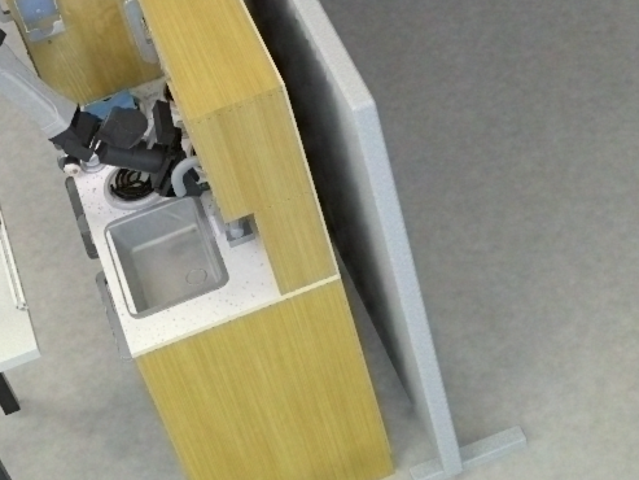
Quick check: how far is the freezer door at (3, 14) from the tap spout at (176, 177)?
About 58 centimeters.
Which lies at the greater depth: the point at (302, 415) or the point at (27, 164)?
The point at (27, 164).
What's the distance from my viewpoint to the tap spout at (176, 177)?
About 297 centimeters.
Is the point at (97, 335) farther from the camera than the point at (327, 371), or is it the other way around?
The point at (97, 335).
Determine whether the freezer door at (3, 14) is located at a distance greater than 200 centimeters from the camera. Return a boolean.
True
